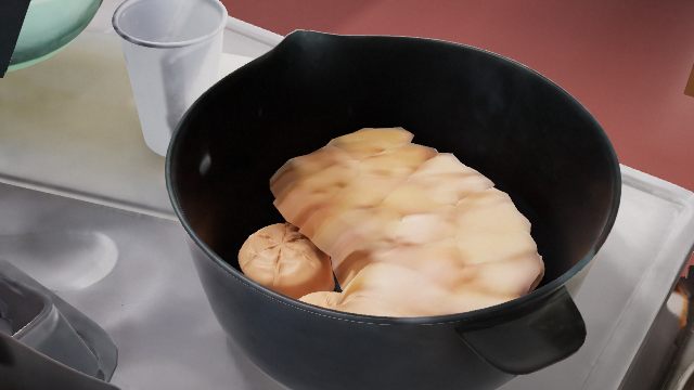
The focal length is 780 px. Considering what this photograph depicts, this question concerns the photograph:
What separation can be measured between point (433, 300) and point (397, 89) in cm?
15.4

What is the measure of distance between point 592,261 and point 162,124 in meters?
0.28

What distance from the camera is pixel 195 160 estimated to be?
0.40m

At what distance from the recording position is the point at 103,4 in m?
0.70

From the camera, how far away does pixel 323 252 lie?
0.42 meters

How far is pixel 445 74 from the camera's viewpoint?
1.505ft

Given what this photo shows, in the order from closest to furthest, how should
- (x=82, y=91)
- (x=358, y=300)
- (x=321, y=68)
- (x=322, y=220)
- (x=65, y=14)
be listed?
(x=358, y=300), (x=322, y=220), (x=321, y=68), (x=65, y=14), (x=82, y=91)

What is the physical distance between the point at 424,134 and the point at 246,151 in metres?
0.11

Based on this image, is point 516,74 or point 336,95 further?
point 336,95

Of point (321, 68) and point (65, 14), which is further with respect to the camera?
point (65, 14)

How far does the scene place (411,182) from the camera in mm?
432

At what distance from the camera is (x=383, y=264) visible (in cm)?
38.5

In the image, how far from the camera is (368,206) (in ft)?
1.38

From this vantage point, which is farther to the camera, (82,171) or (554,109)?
(82,171)

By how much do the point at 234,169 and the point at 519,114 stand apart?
16.5 cm

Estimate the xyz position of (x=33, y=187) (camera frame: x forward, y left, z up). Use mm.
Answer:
(503, 203, 5)

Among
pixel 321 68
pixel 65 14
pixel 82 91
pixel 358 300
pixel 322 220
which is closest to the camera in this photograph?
pixel 358 300

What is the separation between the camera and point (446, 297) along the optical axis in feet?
1.21

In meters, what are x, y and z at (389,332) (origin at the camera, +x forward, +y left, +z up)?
(0.298, -0.016, -0.053)

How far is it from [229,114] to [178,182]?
6.8 centimetres

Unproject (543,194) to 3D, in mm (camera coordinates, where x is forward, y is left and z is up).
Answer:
(438, -111, 0)

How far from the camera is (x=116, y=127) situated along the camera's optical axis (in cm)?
54.3

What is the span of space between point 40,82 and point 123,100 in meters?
0.07
